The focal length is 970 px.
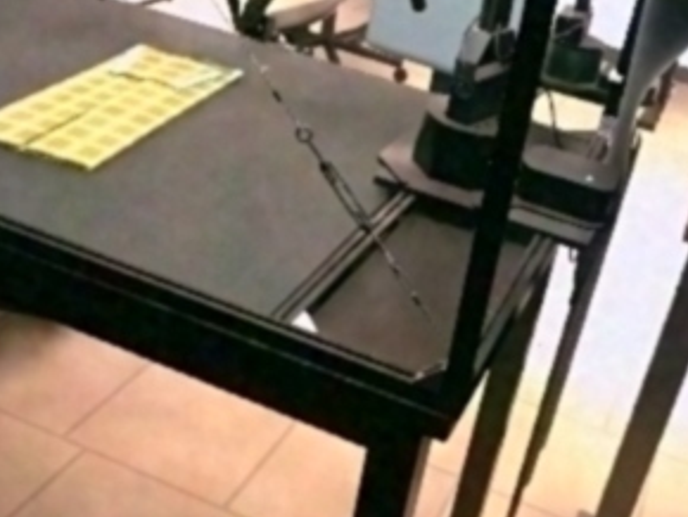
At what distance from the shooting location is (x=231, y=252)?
1025 mm

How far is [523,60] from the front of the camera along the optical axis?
69.1 cm

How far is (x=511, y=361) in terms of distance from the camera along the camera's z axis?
1.525 m

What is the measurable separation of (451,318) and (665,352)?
0.717 metres

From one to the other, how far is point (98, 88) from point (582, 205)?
66.6cm

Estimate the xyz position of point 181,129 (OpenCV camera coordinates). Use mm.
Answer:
(-211, -170, 1278)

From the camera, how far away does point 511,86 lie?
0.697 m

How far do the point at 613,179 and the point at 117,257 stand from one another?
583 millimetres

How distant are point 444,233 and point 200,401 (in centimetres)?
100.3

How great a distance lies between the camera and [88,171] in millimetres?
1137

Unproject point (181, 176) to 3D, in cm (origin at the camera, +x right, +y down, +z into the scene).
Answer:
(-19.1, -9.8, 116.0)

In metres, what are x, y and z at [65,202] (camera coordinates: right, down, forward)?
(-0.300, -0.061, 1.067)

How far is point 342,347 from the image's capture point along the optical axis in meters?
0.873

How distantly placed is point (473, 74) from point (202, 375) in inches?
18.12

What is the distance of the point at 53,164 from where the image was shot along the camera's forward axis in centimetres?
113.9

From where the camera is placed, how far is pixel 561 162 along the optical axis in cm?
117.2

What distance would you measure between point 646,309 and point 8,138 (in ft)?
6.147

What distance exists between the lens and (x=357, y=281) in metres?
1.013
